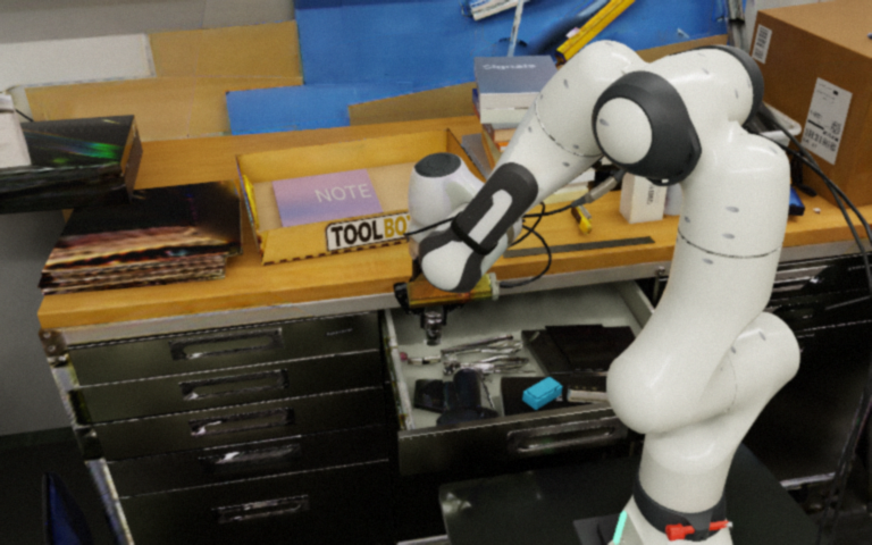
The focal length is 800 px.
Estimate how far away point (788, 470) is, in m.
1.992
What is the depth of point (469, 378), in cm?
139.5
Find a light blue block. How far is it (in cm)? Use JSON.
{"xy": [544, 396], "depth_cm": 134.8}
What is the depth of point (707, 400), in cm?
92.1
